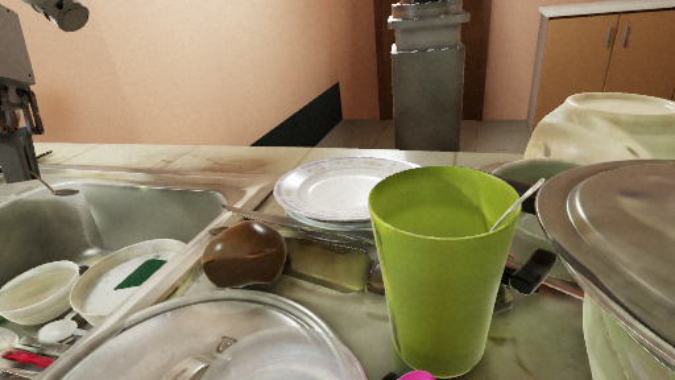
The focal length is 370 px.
For the lime green plastic tumbler at (429, 209) versus pixel (153, 118), the deeper object is pixel (153, 118).
The distance from pixel (220, 337) to the lime green plastic tumbler at (429, 209) is 19 centimeters.
Pixel (371, 240) appears at a camera distance of 38 centimeters.
Of pixel (214, 263) and pixel (88, 63), the more remote from the camera is pixel (88, 63).
Between pixel (560, 246) and pixel (58, 78), the one more in the foreground is pixel (560, 246).
The distance from the camera to pixel (220, 337) is 30 centimeters.
The estimated distance from pixel (214, 263) to pixel (560, 246) is 29 centimeters.
